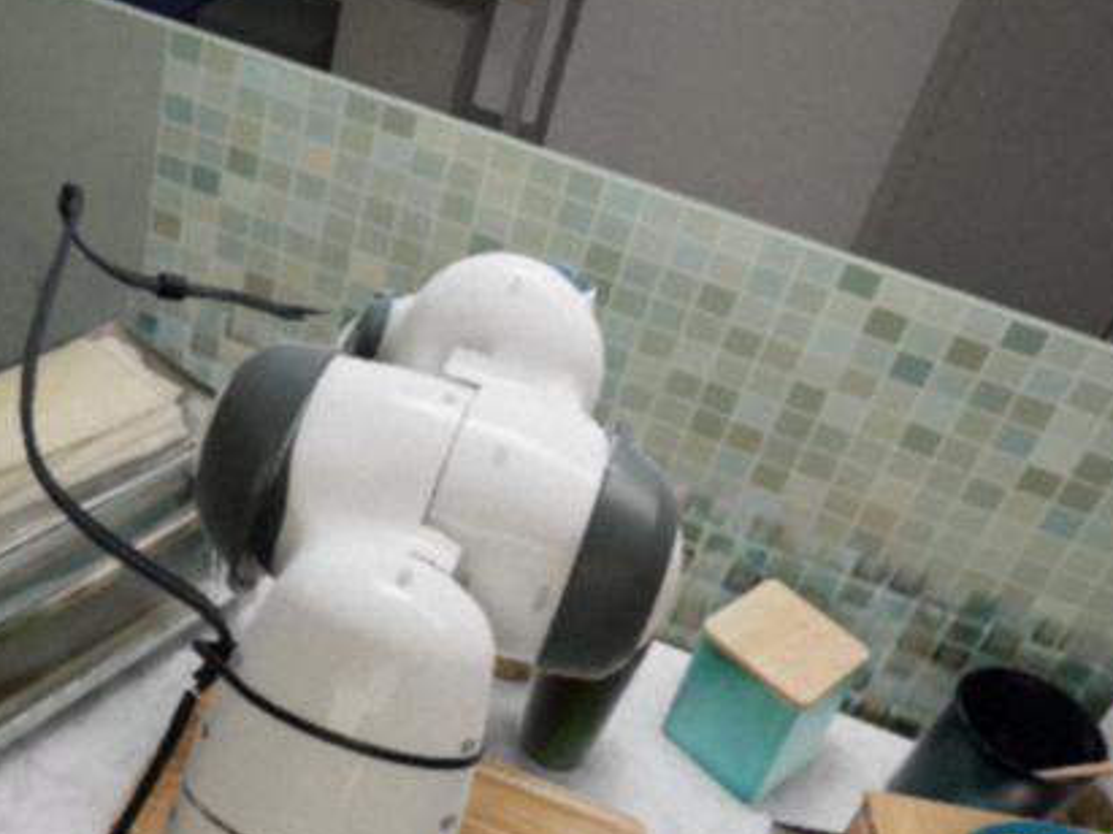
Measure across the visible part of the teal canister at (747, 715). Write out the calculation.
Actual span ≈ 15.0 cm
Edges: (677, 685), (817, 746)
Span in pixels = √((817 − 677)² + (746 − 685)²) = 153 px
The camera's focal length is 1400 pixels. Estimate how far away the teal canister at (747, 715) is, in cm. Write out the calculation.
Depth = focal length × actual span ÷ span in pixels = 1400 × 15.0 ÷ 153 = 137.3 cm
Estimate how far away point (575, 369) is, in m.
0.65
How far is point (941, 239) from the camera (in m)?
2.61
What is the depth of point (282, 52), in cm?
294.6
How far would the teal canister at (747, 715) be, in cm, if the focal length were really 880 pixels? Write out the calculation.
Depth = focal length × actual span ÷ span in pixels = 880 × 15.0 ÷ 153 = 86.3 cm
